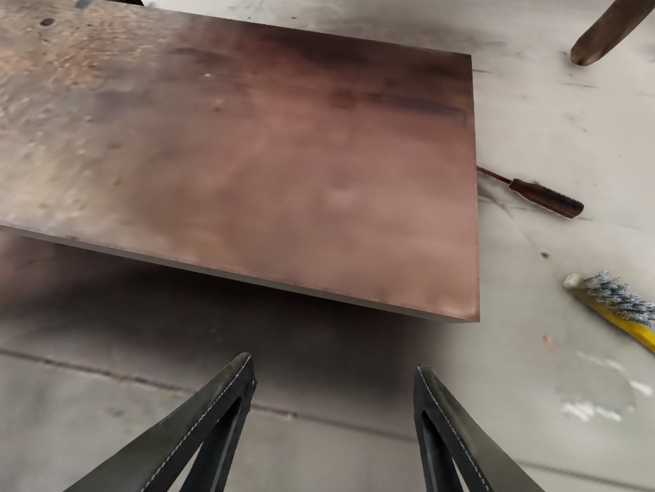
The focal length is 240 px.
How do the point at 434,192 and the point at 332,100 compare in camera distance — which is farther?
the point at 332,100

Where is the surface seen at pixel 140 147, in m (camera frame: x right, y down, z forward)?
(-0.087, -0.046, 0.118)

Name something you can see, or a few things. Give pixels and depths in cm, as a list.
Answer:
- thin dark handled screwdriver [528,191]: 19.4 cm

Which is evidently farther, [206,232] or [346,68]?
[346,68]

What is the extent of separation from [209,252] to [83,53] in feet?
0.51

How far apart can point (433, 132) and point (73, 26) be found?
22.4 cm

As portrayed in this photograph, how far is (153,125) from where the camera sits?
0.405 ft

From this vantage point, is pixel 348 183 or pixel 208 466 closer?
pixel 208 466

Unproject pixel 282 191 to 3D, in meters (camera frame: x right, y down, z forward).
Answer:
(-0.019, -0.024, 0.108)

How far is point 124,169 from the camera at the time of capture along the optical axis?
0.11 metres

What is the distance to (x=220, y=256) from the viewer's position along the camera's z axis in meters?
0.10

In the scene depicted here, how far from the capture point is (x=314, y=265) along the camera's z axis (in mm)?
94

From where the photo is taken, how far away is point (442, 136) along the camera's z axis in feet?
0.40

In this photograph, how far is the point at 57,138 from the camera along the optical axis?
12.0cm

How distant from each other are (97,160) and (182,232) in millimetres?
58

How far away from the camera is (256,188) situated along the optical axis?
10.9 centimetres

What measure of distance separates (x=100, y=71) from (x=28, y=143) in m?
0.05

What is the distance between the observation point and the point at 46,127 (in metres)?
0.12
